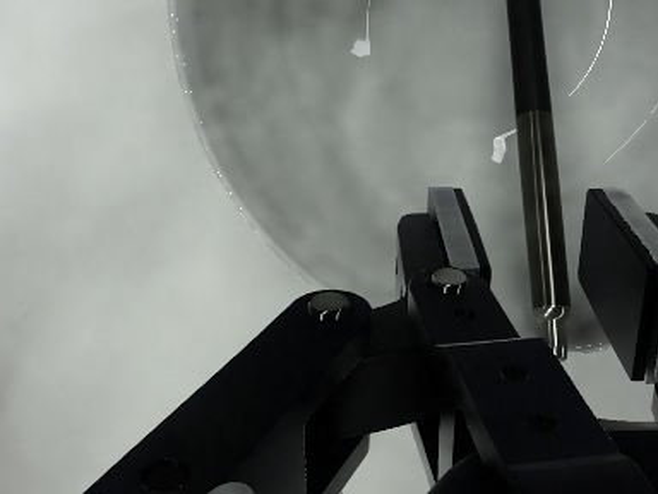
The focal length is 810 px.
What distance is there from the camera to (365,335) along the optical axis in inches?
4.47

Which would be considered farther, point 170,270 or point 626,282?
point 170,270

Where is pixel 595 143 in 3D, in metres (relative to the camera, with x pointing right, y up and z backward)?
(0.078, 0.030, -0.233)

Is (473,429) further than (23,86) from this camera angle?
No

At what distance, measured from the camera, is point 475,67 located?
0.238 metres

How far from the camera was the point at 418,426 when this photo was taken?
0.402ft

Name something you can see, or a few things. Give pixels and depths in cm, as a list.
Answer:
- slim rod (526,14): 19.8 cm

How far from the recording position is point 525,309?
0.194 meters

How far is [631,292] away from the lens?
13.6 centimetres

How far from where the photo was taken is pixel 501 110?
0.240 metres

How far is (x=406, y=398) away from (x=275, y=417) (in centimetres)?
3.0

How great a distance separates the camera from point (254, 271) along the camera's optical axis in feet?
0.869

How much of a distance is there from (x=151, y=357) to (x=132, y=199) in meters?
0.054

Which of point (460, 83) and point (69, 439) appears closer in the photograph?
point (460, 83)

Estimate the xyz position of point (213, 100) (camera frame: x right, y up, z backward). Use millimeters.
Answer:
(-24, 31, -173)

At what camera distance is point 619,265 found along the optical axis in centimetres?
14.2

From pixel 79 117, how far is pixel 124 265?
0.048m

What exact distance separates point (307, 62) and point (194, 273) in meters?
0.082
